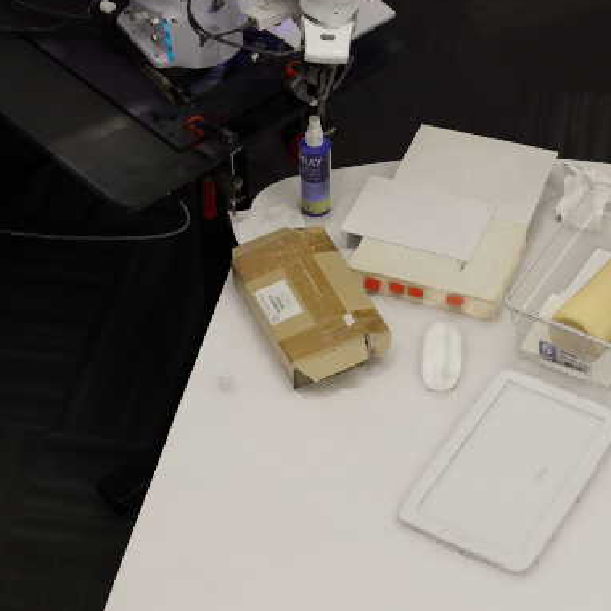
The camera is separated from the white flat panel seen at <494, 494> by 9ft.
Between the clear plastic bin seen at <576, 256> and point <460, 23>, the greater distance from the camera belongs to point <460, 23>.
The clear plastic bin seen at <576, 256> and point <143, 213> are 5ft apart.
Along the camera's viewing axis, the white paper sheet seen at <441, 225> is 10ft out.
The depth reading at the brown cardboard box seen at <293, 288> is 9ft.
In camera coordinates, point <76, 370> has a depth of 13ft.
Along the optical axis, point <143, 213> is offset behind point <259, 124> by 4ft.
